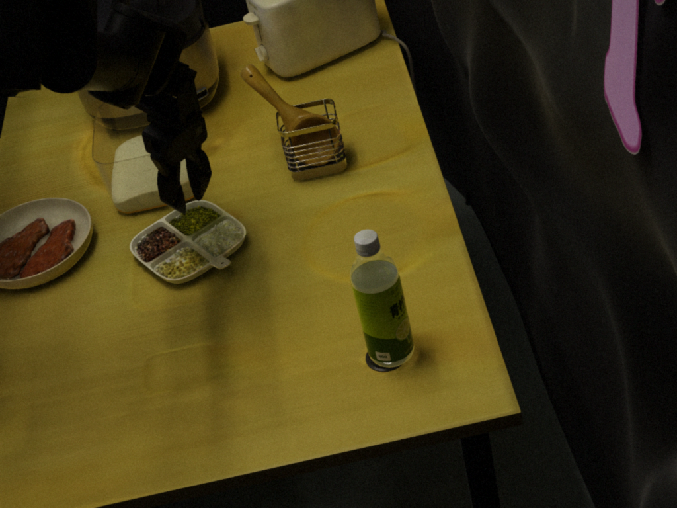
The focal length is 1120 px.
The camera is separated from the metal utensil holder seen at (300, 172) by 6.2ft.
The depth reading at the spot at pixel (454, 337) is 5.1ft.
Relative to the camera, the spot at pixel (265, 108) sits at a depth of 6.9ft.
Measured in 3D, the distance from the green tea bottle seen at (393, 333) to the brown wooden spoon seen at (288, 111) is 1.7ft.
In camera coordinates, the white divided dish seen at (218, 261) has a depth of 5.7ft.
